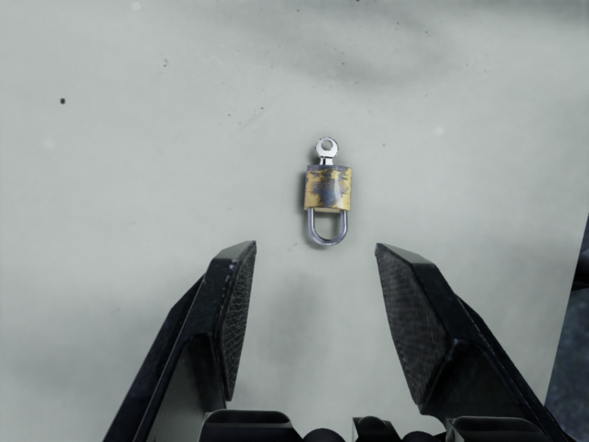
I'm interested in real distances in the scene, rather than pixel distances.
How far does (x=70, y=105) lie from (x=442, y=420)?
8.57 inches

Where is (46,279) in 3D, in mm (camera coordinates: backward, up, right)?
(-142, -30, -127)

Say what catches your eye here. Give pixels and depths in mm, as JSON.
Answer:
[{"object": "brass padlock", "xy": [332, 180], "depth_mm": 147}]

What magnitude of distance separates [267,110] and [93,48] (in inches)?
4.26

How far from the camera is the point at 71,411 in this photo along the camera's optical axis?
0.438ft

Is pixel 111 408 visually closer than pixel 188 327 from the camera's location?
No

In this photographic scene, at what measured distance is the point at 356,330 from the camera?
0.484 feet

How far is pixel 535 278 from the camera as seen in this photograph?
0.518 ft

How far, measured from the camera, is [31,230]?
0.477ft

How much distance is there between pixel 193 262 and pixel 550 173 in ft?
0.71

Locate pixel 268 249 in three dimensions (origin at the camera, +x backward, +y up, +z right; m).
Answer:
(-0.151, -0.015, -0.014)

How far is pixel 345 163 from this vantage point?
162mm

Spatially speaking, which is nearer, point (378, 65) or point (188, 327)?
point (188, 327)

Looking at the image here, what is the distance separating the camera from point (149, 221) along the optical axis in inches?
5.90

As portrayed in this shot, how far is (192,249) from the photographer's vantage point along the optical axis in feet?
0.49

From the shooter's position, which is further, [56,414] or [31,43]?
[31,43]

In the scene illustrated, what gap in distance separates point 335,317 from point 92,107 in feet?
0.59

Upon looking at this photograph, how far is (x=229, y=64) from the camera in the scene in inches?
6.58
